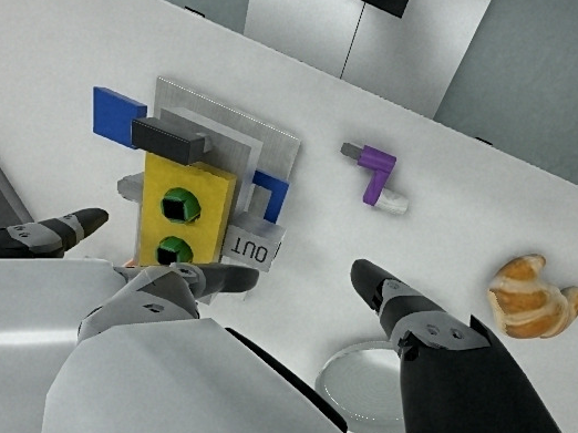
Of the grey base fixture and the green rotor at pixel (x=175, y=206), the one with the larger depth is the grey base fixture.
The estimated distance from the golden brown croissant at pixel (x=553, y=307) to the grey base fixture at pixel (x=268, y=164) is 317 mm.
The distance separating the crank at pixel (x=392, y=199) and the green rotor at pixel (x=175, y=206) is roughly 188 mm.
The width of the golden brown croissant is 93 mm.
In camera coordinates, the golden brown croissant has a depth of 281 mm.
